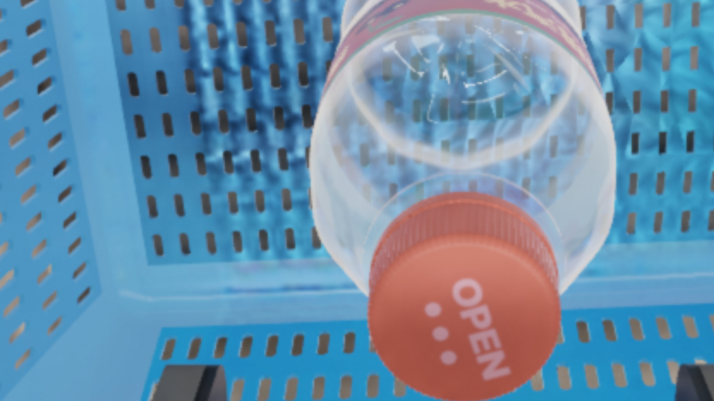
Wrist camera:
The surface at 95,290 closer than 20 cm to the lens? No.
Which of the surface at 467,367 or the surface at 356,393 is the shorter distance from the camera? The surface at 467,367.
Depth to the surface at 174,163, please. 35.8 cm.
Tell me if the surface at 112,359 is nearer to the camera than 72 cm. Yes.
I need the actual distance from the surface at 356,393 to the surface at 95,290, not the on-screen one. 8.2 cm.
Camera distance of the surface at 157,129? 34.9 cm.
